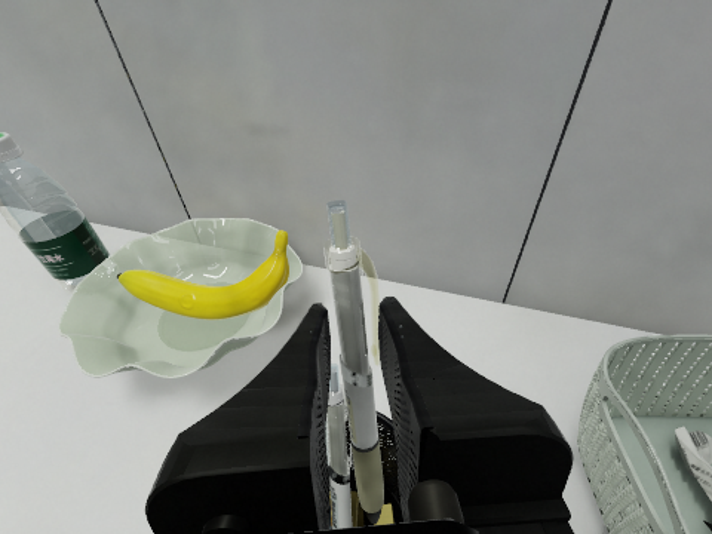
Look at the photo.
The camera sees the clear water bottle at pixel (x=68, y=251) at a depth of 39 cm.
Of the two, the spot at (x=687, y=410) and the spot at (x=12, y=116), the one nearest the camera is the spot at (x=687, y=410).
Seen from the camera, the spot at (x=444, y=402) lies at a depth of 6 cm.
